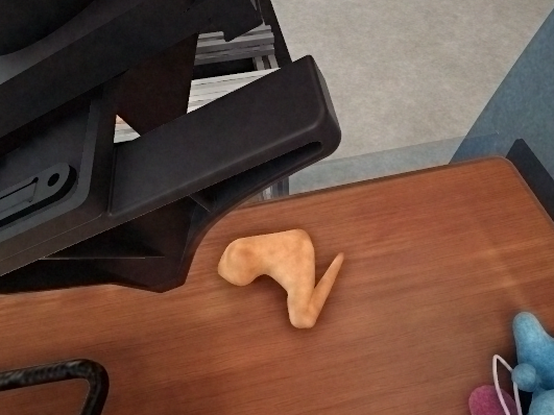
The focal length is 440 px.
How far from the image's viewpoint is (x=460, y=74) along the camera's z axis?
1.349 metres

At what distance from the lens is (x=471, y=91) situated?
1.304 metres

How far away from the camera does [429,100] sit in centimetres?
128.7

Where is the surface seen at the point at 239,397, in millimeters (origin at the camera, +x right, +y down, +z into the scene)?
(-19, 96, 228)

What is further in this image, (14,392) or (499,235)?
(499,235)

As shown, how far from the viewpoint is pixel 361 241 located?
0.275 meters

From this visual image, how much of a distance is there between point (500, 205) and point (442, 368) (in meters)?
0.120

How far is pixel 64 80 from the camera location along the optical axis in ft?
0.304

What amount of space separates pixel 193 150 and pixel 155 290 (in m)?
0.100

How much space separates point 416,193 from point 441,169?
0.030 metres

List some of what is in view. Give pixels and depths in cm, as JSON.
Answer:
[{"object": "toy chicken wing", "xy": [273, 258], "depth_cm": 24.7}]

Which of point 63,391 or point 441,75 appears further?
point 441,75

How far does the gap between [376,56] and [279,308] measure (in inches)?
52.36

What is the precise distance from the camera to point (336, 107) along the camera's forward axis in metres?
1.283

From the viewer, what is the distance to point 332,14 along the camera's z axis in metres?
1.562

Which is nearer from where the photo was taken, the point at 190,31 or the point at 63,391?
the point at 190,31

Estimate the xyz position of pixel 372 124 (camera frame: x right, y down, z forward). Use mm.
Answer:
(279, -241, 1239)

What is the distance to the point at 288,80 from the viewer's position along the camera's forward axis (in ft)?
0.289
